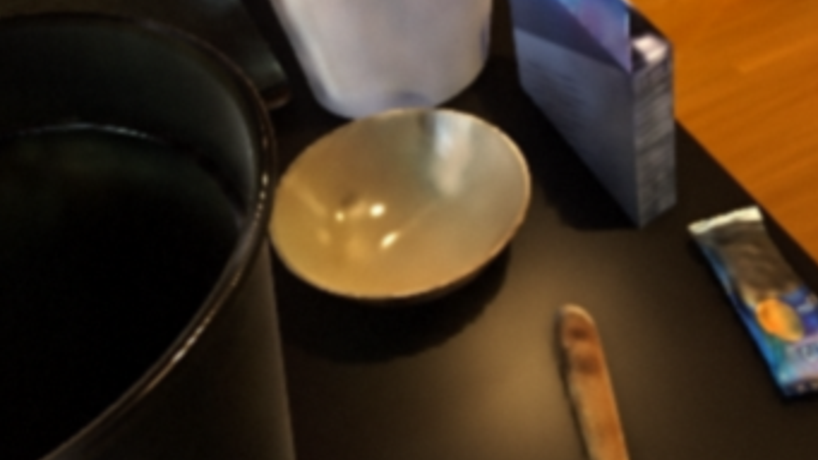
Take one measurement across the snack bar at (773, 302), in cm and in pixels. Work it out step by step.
Real size ≈ 4.3 cm
Opposite edges: (744, 320), (804, 285)
Apparent size = sqrt((804 - 744)^2 + (320 - 285)^2) = 69 px
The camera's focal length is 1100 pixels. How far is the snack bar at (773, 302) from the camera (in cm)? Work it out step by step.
Distance = focal length * real size / apparent size = 1100 * 4.3 / 69 = 68.6 cm
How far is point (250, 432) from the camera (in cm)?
43.8
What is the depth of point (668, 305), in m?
0.683
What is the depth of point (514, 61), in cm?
88.7
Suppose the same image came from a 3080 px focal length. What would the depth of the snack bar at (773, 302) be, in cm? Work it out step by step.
Distance = focal length * real size / apparent size = 3080 * 4.3 / 69 = 191.9 cm
